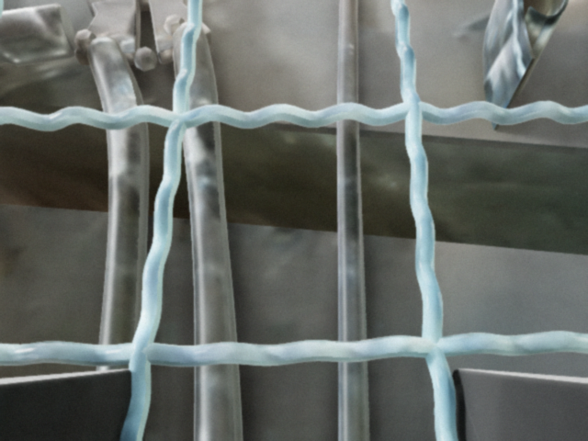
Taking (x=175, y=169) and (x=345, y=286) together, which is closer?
(x=175, y=169)

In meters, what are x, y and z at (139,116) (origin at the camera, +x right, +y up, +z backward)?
(-0.027, 0.018, -0.084)

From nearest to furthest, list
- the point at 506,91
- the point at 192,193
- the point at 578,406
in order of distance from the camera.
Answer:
the point at 578,406 → the point at 192,193 → the point at 506,91

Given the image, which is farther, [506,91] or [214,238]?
[506,91]

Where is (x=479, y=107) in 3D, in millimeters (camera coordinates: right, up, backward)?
(33, 20, -85)

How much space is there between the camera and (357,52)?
268mm

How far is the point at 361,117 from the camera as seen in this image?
0.282 feet

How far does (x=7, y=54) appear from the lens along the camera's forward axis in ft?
0.80

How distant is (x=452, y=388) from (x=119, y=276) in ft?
0.49

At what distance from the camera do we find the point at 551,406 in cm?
4.3

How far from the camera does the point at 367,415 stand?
17.0 cm

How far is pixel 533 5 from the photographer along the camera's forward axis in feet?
0.87

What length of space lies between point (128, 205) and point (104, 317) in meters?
0.05

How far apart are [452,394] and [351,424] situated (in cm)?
11.3

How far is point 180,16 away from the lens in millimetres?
266

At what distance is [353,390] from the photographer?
0.17 m

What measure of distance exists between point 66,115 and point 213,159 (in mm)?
132
